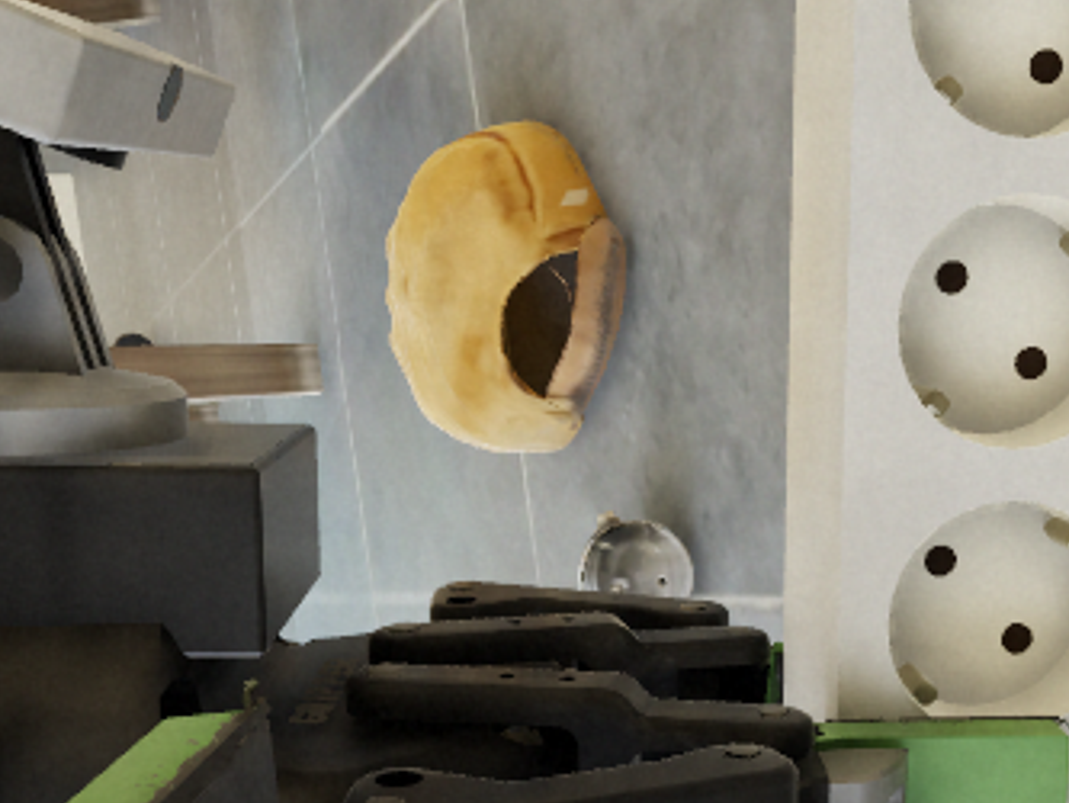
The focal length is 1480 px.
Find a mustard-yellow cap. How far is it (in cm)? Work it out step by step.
Position in the image: (495, 200)
Endpoints: (505, 126), (505, 452)
Apparent span = 452 - 126 = 326 px
Actual span: about 18.7 cm
Depth = focal length * actual span / apparent span = 1480 * 18.7 / 326 = 84.9 cm
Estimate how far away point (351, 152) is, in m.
1.200
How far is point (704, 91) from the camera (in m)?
0.701
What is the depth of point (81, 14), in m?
1.751
